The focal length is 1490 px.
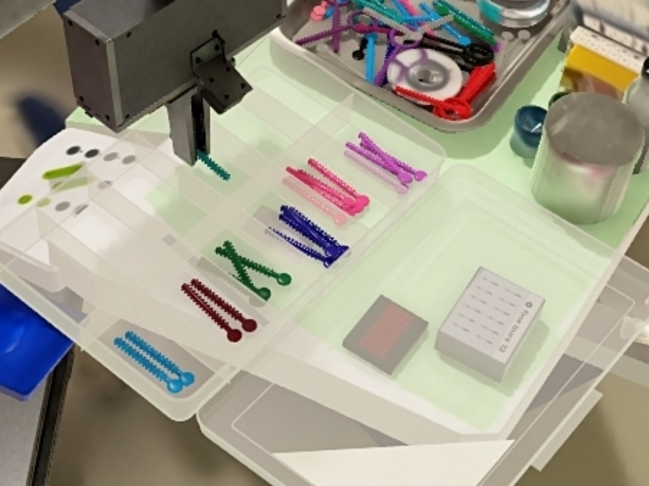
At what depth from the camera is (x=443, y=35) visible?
4.163 feet

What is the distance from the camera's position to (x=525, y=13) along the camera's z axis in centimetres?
125.8

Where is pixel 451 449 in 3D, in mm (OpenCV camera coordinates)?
(84, 136, 995)

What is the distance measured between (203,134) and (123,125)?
0.111 m

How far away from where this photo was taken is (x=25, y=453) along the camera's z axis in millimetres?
1699

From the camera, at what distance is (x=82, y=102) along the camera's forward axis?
3.374 feet

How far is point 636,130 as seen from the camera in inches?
44.12

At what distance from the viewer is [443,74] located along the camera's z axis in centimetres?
122.3

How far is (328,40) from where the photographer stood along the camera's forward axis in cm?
125.3

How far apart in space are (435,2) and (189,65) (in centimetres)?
32.3

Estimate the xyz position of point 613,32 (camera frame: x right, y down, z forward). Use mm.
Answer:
(240, -175, 1220)

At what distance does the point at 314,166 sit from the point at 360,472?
0.914ft

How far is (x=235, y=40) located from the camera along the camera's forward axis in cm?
106.1

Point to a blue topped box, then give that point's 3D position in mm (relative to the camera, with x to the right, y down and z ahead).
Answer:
(631, 12), at (250, -188, 1195)
